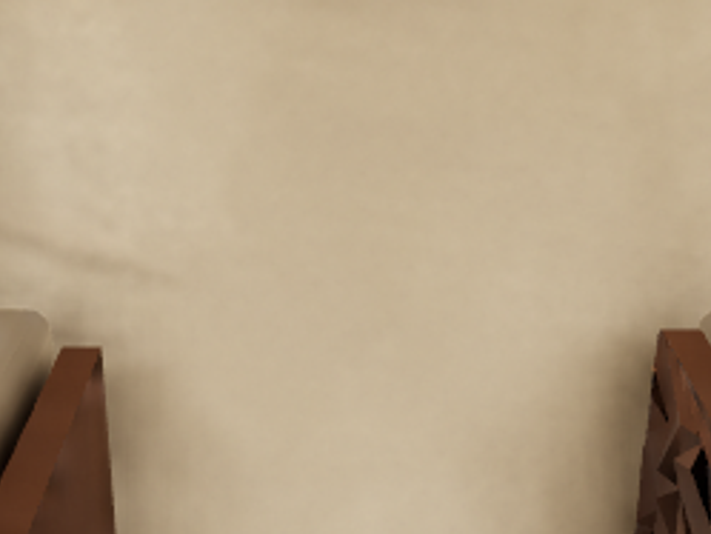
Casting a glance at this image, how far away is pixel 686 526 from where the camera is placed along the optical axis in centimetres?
6.3

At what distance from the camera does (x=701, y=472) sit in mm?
60

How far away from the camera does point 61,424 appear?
0.201 ft

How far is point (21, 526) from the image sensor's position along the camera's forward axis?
53mm

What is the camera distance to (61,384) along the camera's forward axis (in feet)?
0.214
